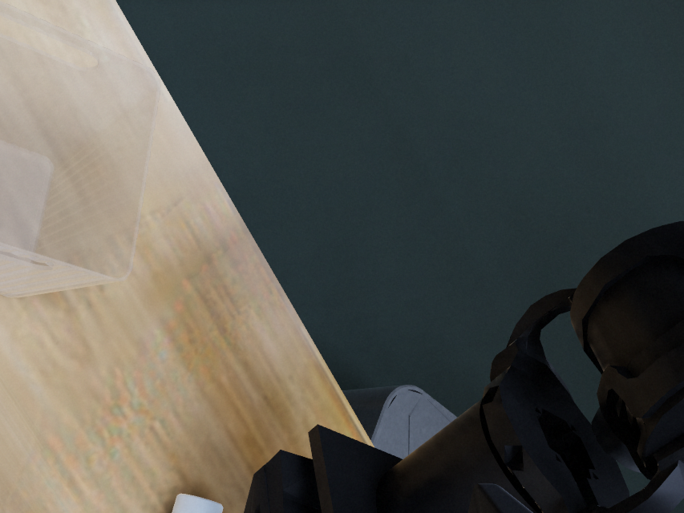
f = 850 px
| the plastic box at (46, 161) left/right of gripper | left |
| the spot at (638, 352) distance (gripper tips) (mm) | 178 |
| the spot at (552, 412) lateral side vs the fingertips | right |
| the spot at (556, 390) left-right relation to gripper | right |
